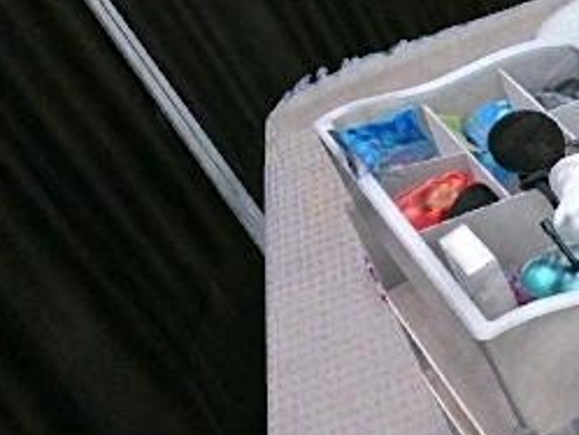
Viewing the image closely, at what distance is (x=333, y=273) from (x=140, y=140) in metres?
0.265

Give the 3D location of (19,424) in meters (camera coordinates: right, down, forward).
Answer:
(-0.212, 0.164, 1.268)

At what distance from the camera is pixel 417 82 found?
1.245 meters

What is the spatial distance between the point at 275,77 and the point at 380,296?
423 mm

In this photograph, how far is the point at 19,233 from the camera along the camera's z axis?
1234 mm

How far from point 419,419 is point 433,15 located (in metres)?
0.717

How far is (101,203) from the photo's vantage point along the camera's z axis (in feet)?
4.171

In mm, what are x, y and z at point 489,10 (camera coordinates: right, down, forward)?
(213, -221, 1645)

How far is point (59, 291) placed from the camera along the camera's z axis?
1.262m

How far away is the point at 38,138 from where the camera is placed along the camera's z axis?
1234 mm

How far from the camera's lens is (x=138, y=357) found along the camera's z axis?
1313 millimetres

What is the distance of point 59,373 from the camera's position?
4.190 ft

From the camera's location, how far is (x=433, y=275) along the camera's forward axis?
645 millimetres

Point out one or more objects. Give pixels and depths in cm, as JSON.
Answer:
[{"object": "blue plastic packet", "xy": [373, 159], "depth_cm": 72.4}]

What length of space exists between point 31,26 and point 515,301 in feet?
2.207
